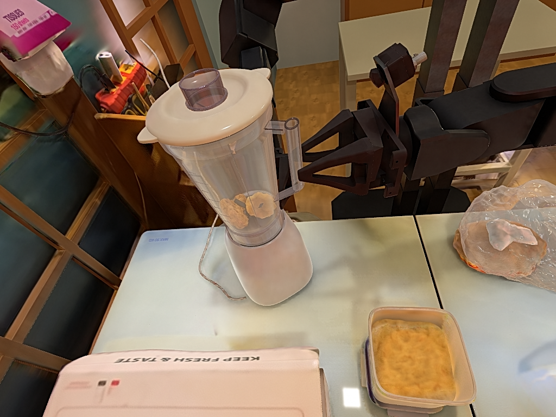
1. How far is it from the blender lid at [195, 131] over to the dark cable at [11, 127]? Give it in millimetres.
Approximately 393 millimetres.
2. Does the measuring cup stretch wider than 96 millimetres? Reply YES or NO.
NO.
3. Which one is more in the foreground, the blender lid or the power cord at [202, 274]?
The blender lid is closer.
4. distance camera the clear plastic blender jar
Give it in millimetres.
Somewhere near 304 millimetres.
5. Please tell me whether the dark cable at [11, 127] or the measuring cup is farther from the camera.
The dark cable is further.
